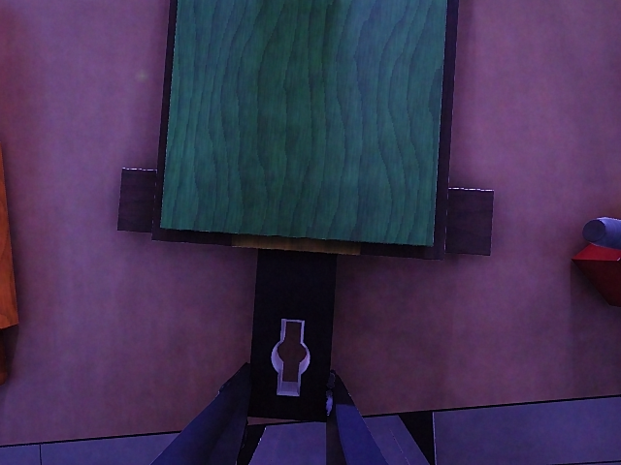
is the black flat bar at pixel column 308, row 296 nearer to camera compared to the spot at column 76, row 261 Yes.
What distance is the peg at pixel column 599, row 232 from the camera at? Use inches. 3.7in.
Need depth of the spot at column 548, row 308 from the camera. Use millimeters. 124mm.
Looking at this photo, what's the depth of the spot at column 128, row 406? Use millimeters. 129mm.
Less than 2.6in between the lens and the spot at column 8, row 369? No.
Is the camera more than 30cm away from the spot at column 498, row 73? No.
